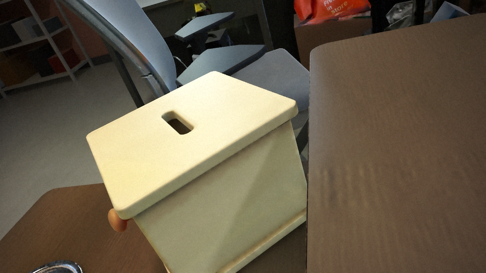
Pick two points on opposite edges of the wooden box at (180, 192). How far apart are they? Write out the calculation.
Real size ~ 16.8 cm
Edges: (112, 227), (294, 136)
Size in the image = sqrt((294 - 112)**2 + (227 - 136)**2) = 203 px
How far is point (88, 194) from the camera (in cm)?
43.8
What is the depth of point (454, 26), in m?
0.25
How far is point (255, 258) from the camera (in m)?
0.28
